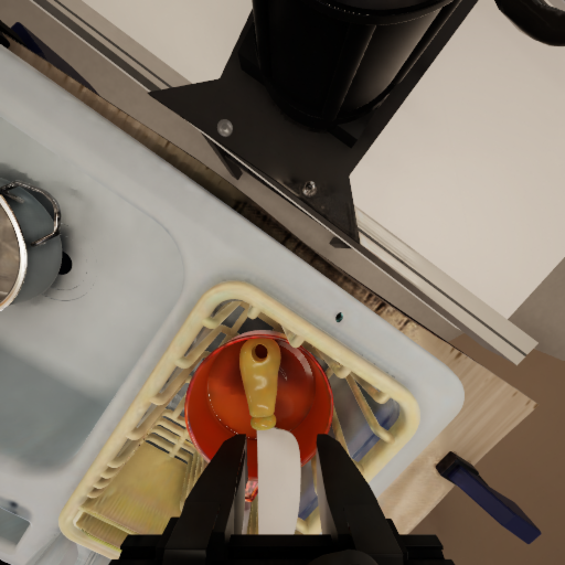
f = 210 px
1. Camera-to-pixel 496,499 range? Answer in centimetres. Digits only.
19.9
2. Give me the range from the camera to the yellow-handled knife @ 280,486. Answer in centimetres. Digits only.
12.5
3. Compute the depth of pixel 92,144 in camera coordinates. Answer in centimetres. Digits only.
9.2
